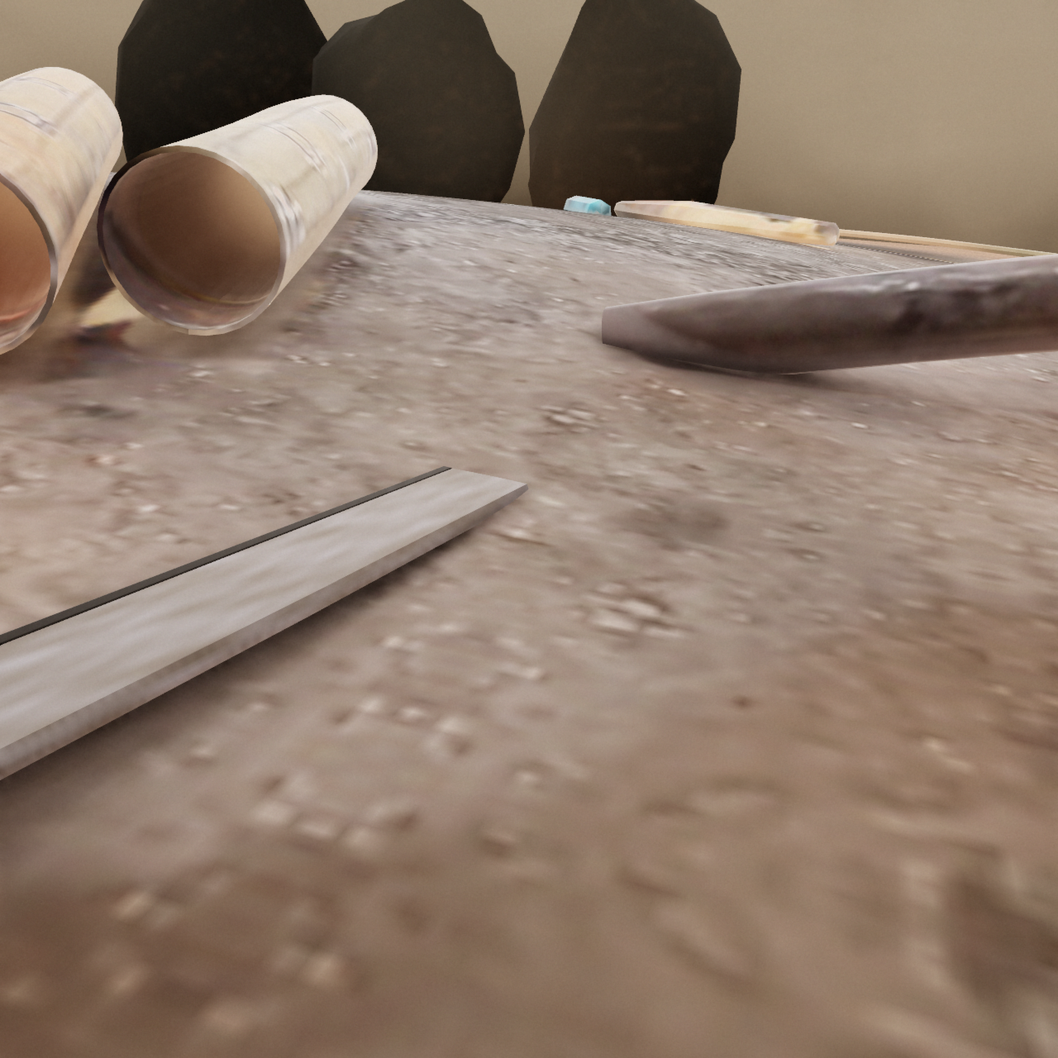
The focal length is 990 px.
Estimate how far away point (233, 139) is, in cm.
30.1
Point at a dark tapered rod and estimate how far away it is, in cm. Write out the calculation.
Pixel: (771, 333)
Endpoints: (828, 278), (836, 370)
Size in pixels = sqrt((836 - 828)^2 + (370 - 278)^2) = 92 px
Actual size: about 3.3 cm
Depth = focal length * actual size / size in pixels = 990 * 3.3 / 92 = 35.5 cm
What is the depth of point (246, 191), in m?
0.440
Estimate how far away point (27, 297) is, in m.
0.296
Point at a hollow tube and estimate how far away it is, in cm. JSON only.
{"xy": [165, 213], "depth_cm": 33.4}
